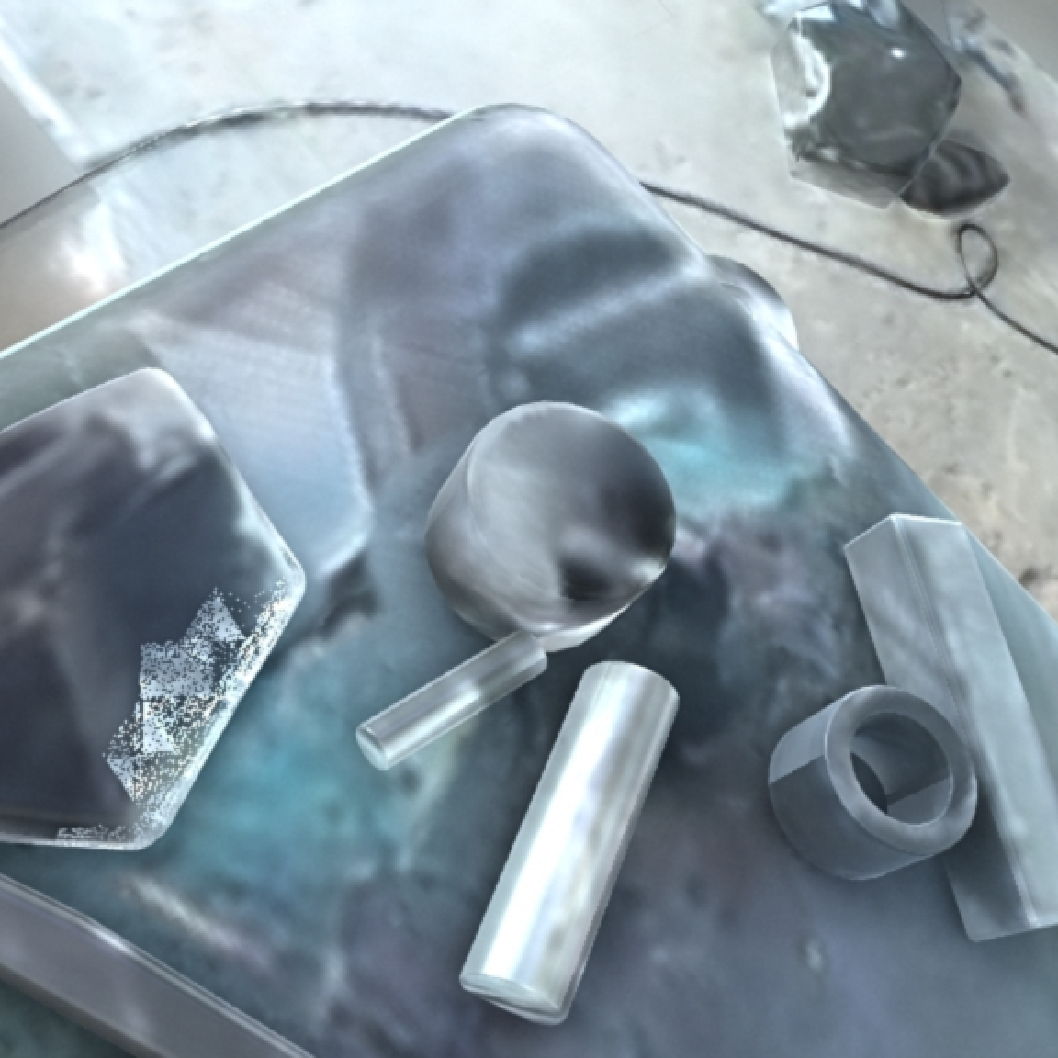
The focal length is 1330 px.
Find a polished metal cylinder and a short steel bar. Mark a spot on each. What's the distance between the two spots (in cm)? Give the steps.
Polished metal cylinder: pixel (561, 847), depth ~ 14.0 cm
Short steel bar: pixel (1005, 858), depth ~ 15.1 cm
Gap across the image ~ 5.3 cm
Depth gap = 15.1 - 14.0 = 1.1 cm
Total distance = sqrt(gap across the image**2 + depth gap**2) = sqrt(5.3**2 + 1.1**2) = 5.4 cm
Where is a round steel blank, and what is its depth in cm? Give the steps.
Location: (592, 507)
Edge pixels: (464, 620), (631, 434)
Size in pixels = sqrt((631 - 464)**2 + (620 - 434)**2) = 250 px
Actual size ~ 2.9 cm
Depth = focal length * actual size / size in pixels = 1330 * 2.9 / 250 = 15.4 cm
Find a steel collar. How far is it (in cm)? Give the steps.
Location: (919, 763)
Edge pixels: (782, 828), (960, 739)
Size in pixels = sqrt((960 - 782)**2 + (828 - 739)**2) = 199 px
Actual size ~ 2.3 cm
Depth = focal length * actual size / size in pixels = 1330 * 2.3 / 199 = 15.4 cm
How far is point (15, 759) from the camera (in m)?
0.14
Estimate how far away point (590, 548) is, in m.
0.15
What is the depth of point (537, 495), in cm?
14.9
